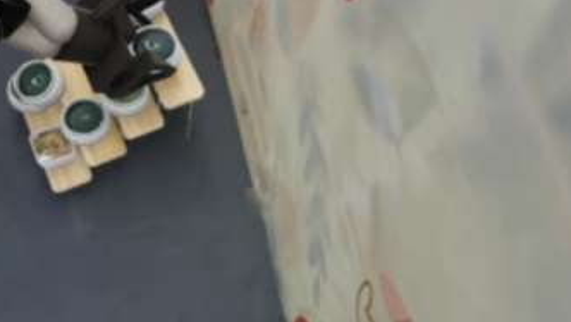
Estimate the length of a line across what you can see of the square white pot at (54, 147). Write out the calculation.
Real size ≈ 5.7 cm
Edge pixels: (47, 129), (60, 168)
Size in the image = sqrt((60 - 47)^2 + (168 - 129)^2) = 41 px
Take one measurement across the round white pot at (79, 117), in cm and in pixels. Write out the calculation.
Real size ≈ 6.6 cm
Edge pixels: (67, 104), (102, 139)
Size in the image = sqrt((102 - 67)^2 + (139 - 104)^2) = 49 px
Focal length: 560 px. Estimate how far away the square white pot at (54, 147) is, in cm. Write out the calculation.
Distance = focal length * real size / size in the image = 560 * 5.7 / 41 = 77.9 cm
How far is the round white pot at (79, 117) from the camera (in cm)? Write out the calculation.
Distance = focal length * real size / size in the image = 560 * 6.6 / 49 = 75.4 cm
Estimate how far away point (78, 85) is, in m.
0.80
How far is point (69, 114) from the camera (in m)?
0.75
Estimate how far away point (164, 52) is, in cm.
66.7
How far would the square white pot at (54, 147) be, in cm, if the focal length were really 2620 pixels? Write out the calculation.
Distance = focal length * real size / size in the image = 2620 * 5.7 / 41 = 364.2 cm
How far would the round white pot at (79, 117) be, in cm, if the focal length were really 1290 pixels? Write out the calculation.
Distance = focal length * real size / size in the image = 1290 * 6.6 / 49 = 173.8 cm
